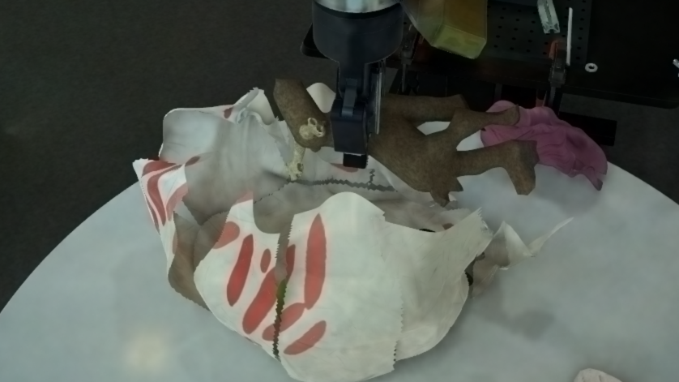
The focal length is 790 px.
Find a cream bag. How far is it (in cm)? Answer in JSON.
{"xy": [389, 272], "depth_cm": 78.4}
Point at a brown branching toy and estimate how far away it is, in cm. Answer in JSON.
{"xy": [409, 150], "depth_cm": 69.0}
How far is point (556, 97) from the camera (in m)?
1.225
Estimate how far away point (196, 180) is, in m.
1.048
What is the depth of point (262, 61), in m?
2.465
